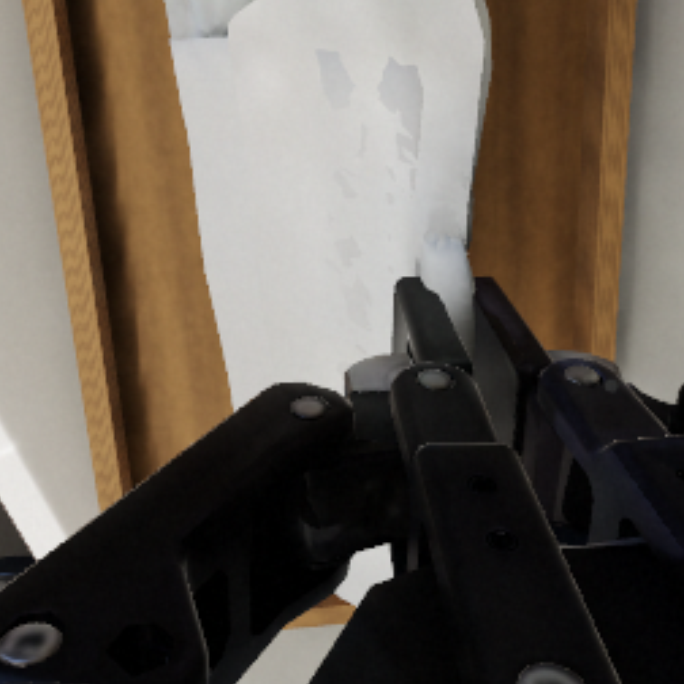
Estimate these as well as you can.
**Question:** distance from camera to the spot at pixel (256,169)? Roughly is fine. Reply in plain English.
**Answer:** Looks like 9 in.

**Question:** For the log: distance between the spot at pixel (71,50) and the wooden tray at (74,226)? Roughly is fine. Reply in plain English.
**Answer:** About 2 in apart.

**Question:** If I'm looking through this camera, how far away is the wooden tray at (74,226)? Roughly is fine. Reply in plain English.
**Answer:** Maybe 10 in.

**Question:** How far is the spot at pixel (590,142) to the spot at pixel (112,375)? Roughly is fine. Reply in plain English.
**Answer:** About 7 in, straight-line.

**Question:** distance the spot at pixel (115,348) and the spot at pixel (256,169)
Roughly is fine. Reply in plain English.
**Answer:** I get 4 in.

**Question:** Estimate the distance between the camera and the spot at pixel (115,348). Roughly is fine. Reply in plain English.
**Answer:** Close to 12 in.

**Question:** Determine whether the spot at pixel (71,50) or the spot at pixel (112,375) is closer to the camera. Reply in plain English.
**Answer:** The spot at pixel (71,50) is closer to the camera.

